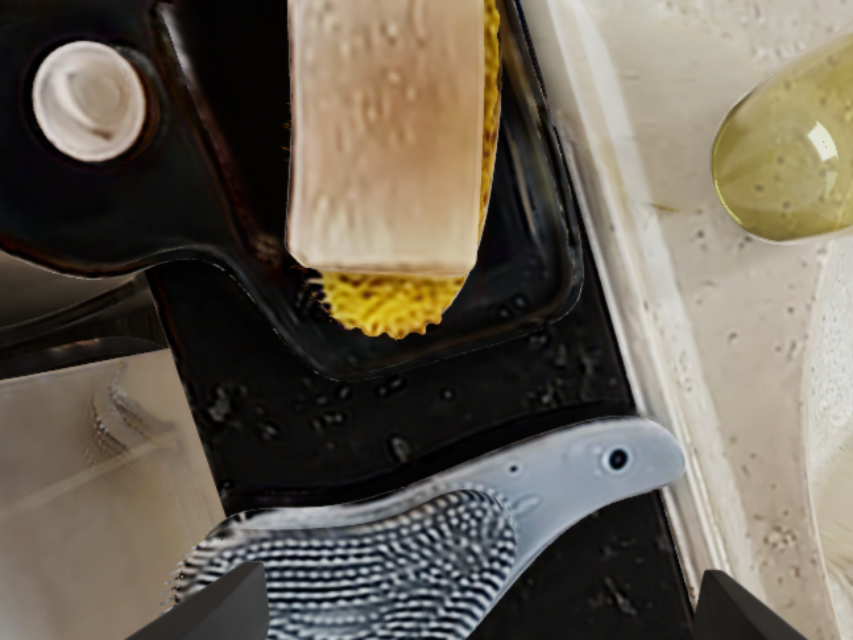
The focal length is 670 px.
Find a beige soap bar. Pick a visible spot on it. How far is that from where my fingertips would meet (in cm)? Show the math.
Where the fingertips would meet: at (483, 594), depth ≈ 11.1 cm
Beige soap bar: at (352, 192), depth ≈ 16.2 cm
Ahead = object depth - fingertip depth = 16.2 - 11.1 = 5.1 cm
Right of the fingertips ≈ -3.4 cm
Down from the fingertips ≈ -7.7 cm
Total distance = √(ahead² + right² + down²) = √(5.1² + (-3.4)² + (-7.7)²) = 9.8 cm
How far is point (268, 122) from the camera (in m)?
0.233
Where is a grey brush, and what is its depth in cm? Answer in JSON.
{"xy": [454, 535], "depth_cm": 21.6}
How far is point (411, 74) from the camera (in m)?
0.163
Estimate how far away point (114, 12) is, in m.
0.215
